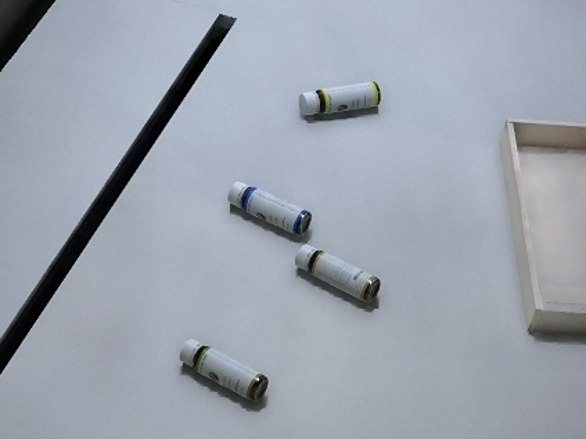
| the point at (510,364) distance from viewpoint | 2.3 m |
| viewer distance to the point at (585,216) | 2.5 m |
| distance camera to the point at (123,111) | 2.6 m |
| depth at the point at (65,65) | 2.6 m |
